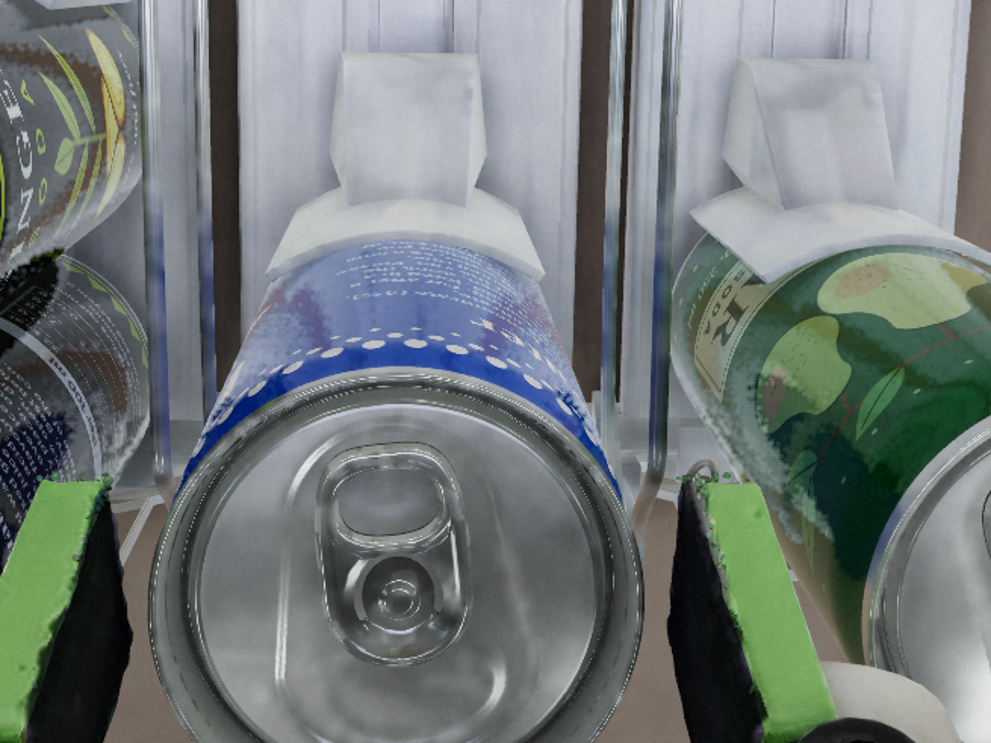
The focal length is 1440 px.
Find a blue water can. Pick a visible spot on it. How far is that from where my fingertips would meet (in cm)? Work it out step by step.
Where the fingertips would meet: pixel (405, 533), depth ≈ 16.6 cm
Blue water can: pixel (445, 432), depth ≈ 15.1 cm
Ahead = object depth - fingertip depth = 15.1 - 16.6 = -1.5 cm
Right of the fingertips ≈ 0.5 cm
Down from the fingertips ≈ -1.4 cm
Distance = √(ahead² + right² + down²) = √((-1.5)² + 0.5² + (-1.4)²) = 2.1 cm
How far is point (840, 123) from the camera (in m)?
0.26
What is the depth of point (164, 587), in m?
0.15
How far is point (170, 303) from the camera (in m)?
0.28
